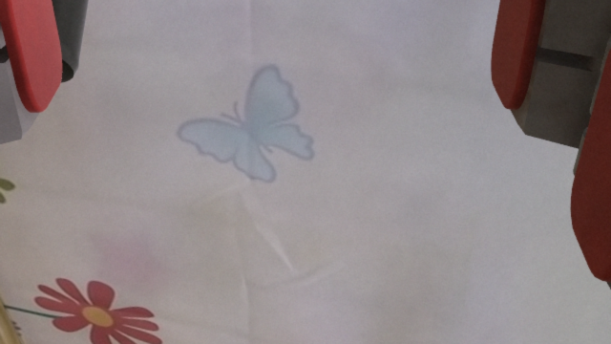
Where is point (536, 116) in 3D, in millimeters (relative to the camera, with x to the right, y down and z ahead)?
(47, -11, 116)

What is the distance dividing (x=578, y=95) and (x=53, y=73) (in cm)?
11.2

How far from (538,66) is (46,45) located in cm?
10.4

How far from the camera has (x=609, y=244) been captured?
7.0 centimetres

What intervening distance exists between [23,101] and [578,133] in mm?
110

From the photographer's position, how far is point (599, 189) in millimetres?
75

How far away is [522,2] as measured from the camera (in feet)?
0.381

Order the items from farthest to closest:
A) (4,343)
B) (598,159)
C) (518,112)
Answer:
(4,343) → (518,112) → (598,159)

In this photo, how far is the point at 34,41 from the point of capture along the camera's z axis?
117 millimetres

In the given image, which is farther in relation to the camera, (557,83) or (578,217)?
(557,83)

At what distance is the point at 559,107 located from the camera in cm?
11.2

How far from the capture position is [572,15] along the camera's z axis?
10.5 centimetres

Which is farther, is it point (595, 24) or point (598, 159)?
point (595, 24)

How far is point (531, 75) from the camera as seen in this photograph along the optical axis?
11.5cm

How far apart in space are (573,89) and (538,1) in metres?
0.018

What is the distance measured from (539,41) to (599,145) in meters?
0.041

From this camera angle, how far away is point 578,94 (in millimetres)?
109

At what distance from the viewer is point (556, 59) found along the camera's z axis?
112mm

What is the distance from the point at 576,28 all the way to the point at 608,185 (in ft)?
0.147

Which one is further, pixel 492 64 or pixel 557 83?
pixel 492 64

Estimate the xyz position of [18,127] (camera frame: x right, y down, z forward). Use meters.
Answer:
(-0.057, -0.009, 0.113)

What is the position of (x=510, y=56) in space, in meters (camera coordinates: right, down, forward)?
(0.044, -0.025, 0.124)

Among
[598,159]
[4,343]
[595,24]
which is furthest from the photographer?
[4,343]
